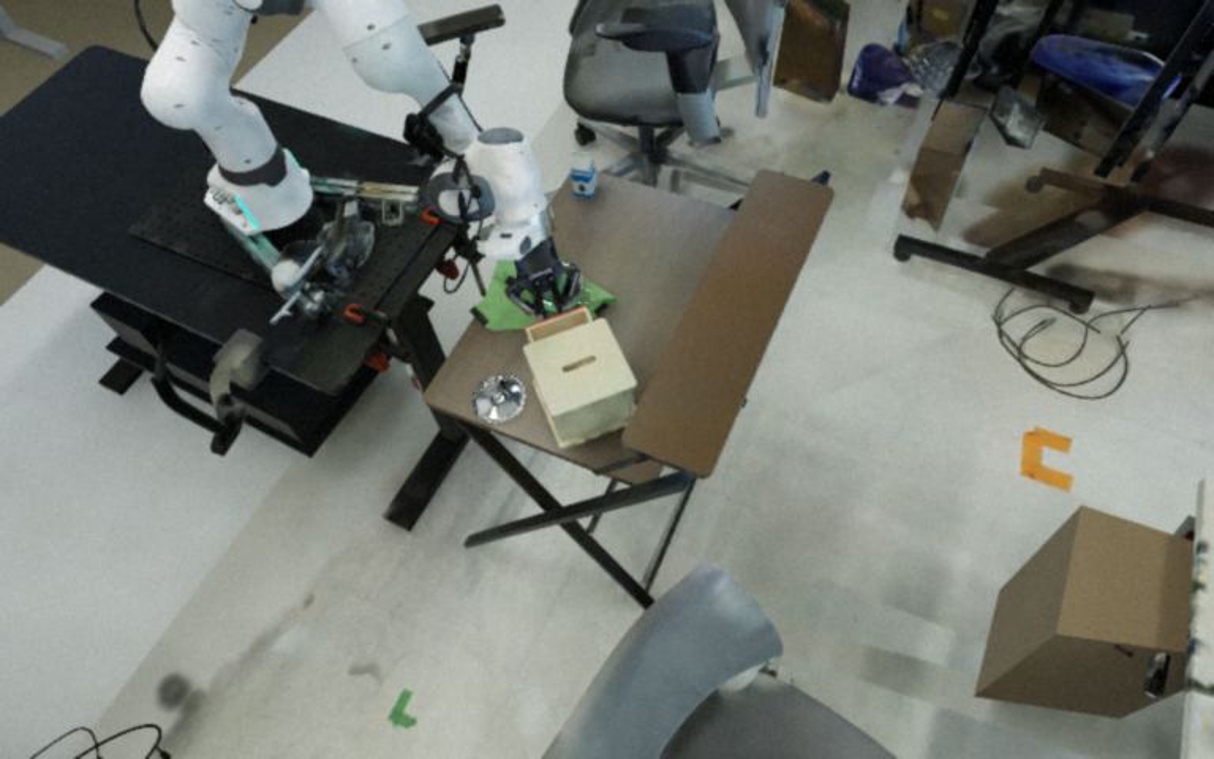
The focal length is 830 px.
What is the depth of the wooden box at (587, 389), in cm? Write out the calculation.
Actual span ≈ 22.1 cm
Opposite edges: (558, 314), (604, 434)
Apparent span = √((604 − 558)² + (434 − 314)²) = 129 px
Distance from the camera = focal length × actual span ÷ apparent span = 830 × 22.1 ÷ 129 = 142.2 cm
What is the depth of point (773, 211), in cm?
148.1
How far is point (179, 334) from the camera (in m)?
2.160
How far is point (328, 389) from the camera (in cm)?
148.7
